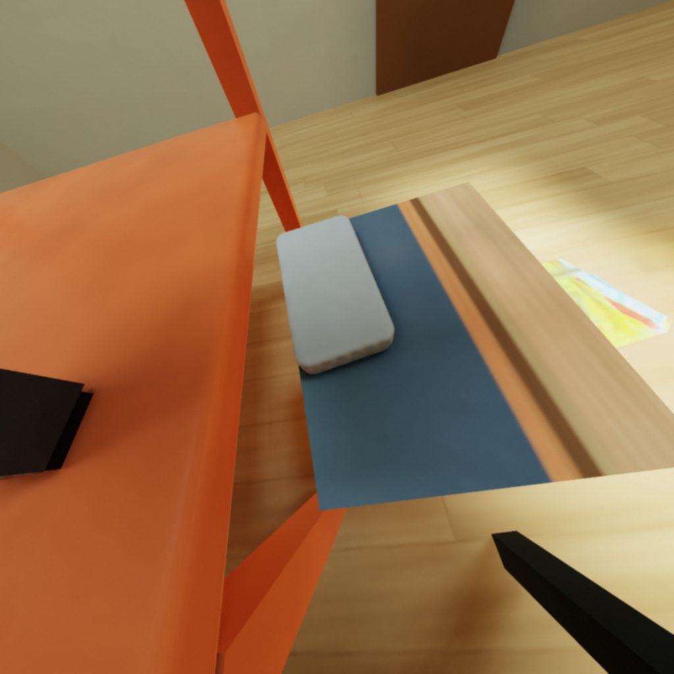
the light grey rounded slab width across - 2.4 inches.
